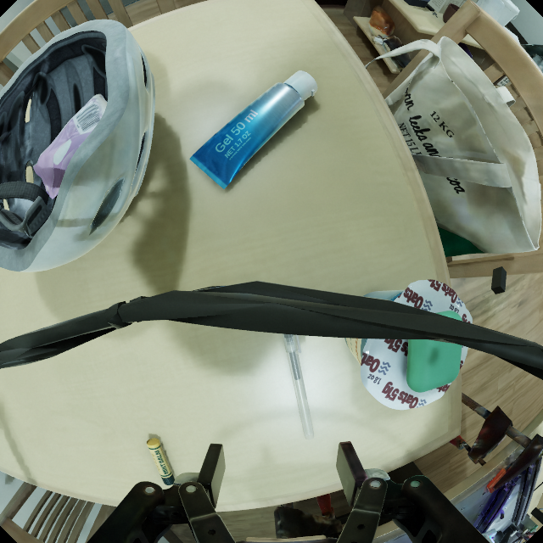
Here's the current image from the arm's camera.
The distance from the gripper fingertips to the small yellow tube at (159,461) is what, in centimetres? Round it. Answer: 19 cm in a straight line.
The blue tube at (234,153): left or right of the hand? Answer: Confirmed: left.
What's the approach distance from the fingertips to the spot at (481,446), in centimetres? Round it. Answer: That'd be 12 cm.
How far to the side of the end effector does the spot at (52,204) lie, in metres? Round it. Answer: About 0.25 m to the left, I think.
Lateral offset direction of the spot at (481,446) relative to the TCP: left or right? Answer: It's right for the spot at (481,446).
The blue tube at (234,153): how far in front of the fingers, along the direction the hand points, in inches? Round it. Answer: Estimated 3 in.
